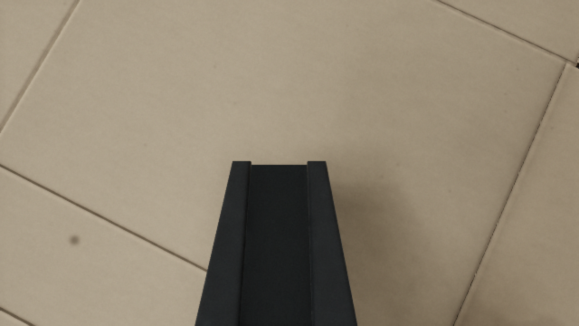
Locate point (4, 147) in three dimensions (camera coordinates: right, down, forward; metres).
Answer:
(-0.099, -0.005, 0.195)

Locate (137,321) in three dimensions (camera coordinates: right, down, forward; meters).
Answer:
(-0.050, 0.052, 0.185)

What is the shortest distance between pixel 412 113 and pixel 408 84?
0.011 meters

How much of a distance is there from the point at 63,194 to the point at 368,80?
11.3cm

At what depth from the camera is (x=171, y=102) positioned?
0.649 ft

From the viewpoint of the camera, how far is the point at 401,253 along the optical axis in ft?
0.622

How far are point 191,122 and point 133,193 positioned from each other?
3.1 cm

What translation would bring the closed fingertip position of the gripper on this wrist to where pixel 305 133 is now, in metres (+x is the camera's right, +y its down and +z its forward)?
(0.008, -0.020, 0.053)

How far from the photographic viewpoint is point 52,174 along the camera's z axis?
193mm

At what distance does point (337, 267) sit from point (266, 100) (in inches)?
3.78

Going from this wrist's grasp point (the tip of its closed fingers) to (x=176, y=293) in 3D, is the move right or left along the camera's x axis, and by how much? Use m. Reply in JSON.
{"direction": "left", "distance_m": 0.035}

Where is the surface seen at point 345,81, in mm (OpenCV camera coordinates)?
(20, -29, 200)

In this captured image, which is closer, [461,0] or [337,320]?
[337,320]

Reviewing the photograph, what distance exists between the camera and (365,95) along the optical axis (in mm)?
199

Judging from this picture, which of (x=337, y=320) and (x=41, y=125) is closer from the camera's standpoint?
(x=337, y=320)

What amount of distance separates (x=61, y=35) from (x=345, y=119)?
10.6 cm

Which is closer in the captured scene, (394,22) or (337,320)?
(337,320)

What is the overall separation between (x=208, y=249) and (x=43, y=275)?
0.055 m

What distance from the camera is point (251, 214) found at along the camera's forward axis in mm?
126

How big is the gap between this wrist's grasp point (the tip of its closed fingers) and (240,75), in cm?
7.1

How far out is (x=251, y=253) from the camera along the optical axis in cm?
11.8

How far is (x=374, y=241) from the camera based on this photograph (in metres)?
0.190

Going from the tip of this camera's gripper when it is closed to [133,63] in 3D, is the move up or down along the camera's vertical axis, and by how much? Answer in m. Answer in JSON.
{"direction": "up", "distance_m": 0.045}

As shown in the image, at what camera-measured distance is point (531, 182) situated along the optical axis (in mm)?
191

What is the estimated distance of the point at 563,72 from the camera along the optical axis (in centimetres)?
20.0
